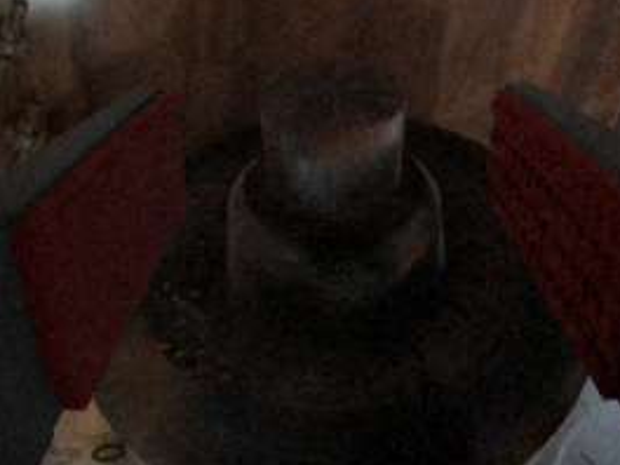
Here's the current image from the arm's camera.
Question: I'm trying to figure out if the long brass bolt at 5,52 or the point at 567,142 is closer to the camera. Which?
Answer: the point at 567,142

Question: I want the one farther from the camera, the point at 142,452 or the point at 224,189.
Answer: the point at 224,189

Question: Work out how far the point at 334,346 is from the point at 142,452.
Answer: 0.045 m

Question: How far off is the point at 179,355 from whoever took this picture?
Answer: 0.123 m

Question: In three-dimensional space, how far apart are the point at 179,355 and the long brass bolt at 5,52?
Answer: 0.084 m

